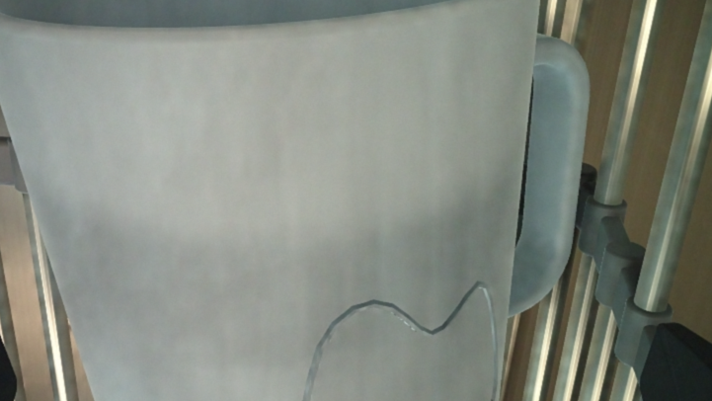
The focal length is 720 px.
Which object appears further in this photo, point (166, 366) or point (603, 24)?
point (603, 24)

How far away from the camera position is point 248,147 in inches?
3.11

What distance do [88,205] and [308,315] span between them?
30mm

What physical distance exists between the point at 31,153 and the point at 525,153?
4.38 inches

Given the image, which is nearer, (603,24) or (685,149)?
(685,149)

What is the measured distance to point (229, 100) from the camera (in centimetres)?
7.6

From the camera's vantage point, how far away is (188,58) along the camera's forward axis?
2.93 inches

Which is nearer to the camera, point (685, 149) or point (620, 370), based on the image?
point (685, 149)

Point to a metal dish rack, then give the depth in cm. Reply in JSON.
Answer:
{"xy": [628, 322], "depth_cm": 14.3}

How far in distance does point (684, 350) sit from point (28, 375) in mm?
363

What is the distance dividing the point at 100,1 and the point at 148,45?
65 mm

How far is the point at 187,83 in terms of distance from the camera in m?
0.076

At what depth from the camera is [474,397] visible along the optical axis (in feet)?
0.378

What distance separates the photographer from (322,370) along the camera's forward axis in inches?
3.74

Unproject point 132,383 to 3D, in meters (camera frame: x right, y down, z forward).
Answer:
(-0.032, 0.026, 0.103)

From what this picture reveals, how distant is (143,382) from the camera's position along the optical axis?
0.331 feet

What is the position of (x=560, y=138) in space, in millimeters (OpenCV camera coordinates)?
(44, -13, 152)

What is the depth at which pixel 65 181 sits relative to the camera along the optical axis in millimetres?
89
